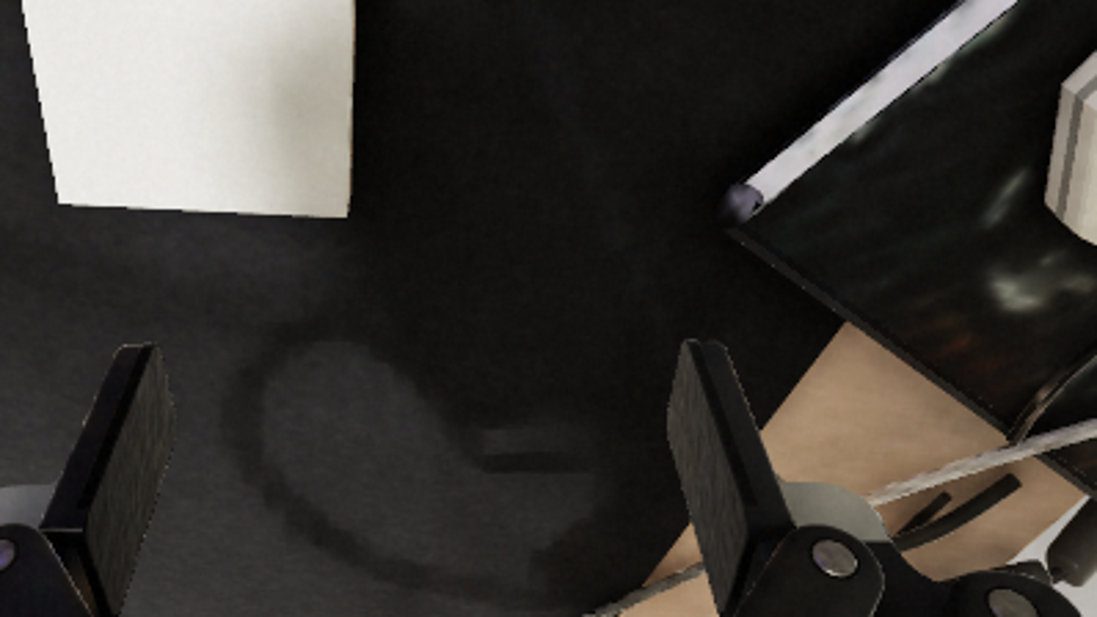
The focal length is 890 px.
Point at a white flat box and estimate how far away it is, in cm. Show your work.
Position in the image: (155, 4)
Endpoints: (33, 53), (352, 53)
Size in the image = 352 − 33 = 319 px
Physical size ≈ 7.4 cm
Distance from the camera = focal length × physical size ÷ size in the image = 890 × 7.4 ÷ 319 = 20.6 cm
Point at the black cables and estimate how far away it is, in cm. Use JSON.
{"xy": [919, 541], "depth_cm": 34.1}
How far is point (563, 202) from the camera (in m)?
0.26
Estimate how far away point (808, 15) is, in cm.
22.8
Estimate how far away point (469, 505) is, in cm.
34.4
